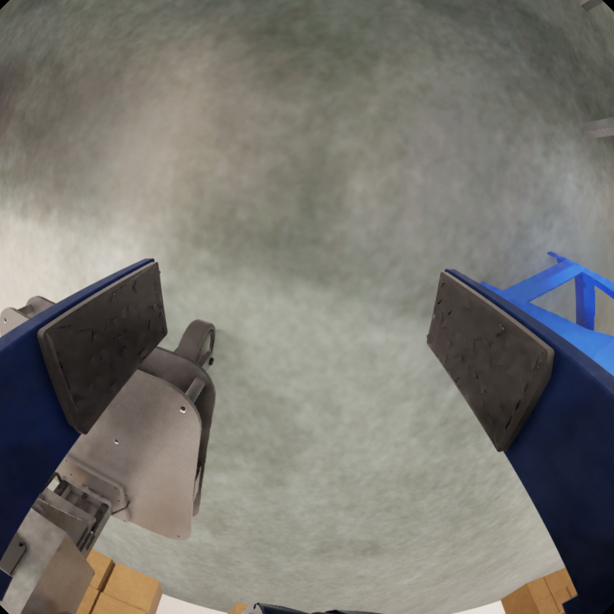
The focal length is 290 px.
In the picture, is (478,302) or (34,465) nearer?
(34,465)

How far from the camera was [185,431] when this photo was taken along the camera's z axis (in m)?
0.420

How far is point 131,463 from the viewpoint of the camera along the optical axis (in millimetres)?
458

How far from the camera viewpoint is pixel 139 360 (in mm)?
73

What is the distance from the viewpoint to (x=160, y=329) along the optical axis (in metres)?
0.087

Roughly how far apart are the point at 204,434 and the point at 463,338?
572 mm

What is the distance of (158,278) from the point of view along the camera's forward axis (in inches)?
3.34

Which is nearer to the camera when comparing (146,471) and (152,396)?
(152,396)

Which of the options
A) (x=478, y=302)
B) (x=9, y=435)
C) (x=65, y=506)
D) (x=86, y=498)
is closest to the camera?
(x=9, y=435)

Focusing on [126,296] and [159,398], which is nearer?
[126,296]

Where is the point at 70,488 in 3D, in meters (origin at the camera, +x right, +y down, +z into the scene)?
(-0.561, 0.431, 0.442)

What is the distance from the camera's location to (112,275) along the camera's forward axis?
2.61 inches

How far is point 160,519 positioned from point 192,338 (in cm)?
46.9

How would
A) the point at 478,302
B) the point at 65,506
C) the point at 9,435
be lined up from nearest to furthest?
1. the point at 9,435
2. the point at 478,302
3. the point at 65,506

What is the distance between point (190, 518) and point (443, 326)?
0.705m

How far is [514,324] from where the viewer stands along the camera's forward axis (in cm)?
4.9

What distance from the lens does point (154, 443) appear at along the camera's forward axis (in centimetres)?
43.4

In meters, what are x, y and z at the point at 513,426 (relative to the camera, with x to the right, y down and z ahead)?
(0.041, 0.024, 0.045)

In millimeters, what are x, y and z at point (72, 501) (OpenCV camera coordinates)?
(-551, 456, 424)

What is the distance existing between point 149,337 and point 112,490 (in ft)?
2.297

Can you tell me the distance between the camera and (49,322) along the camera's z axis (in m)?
0.041

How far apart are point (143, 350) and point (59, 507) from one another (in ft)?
2.225

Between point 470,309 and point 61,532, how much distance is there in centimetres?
47.5
